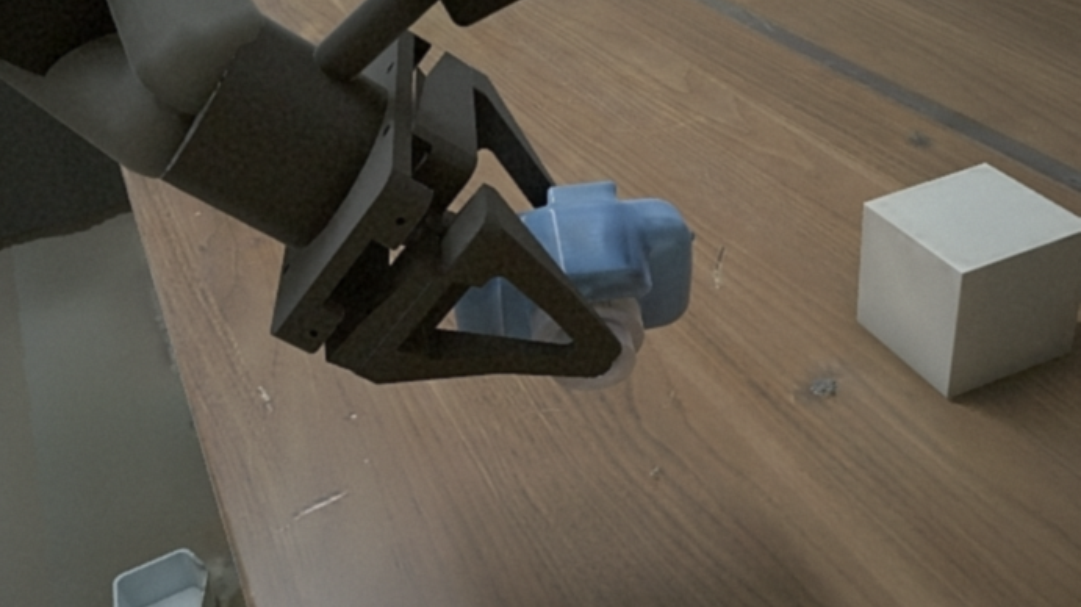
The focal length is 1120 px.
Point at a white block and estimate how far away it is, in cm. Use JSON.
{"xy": [944, 308], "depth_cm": 46.1}
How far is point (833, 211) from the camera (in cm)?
61.1
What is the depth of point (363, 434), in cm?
51.1
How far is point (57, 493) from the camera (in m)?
1.81
